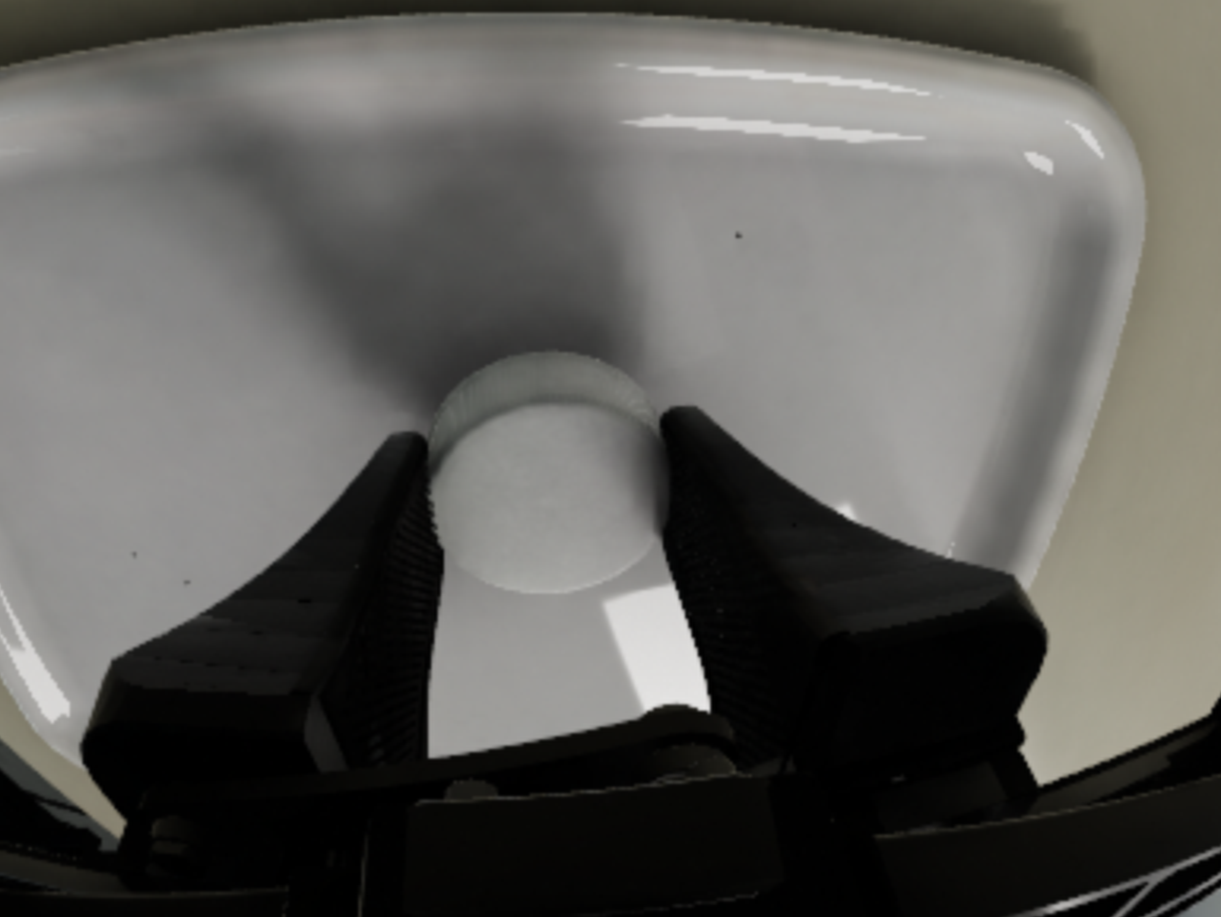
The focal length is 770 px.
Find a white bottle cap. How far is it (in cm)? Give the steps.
Position in the image: (597, 490)
Opposite edges: (424, 472), (669, 472)
Span in the image = 669 - 424 = 245 px
True span ≈ 3.7 cm
Depth = focal length * true span / span in the image = 770 * 3.7 / 245 = 11.6 cm
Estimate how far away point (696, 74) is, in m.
0.104
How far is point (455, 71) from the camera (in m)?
0.104
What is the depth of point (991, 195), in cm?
12.1
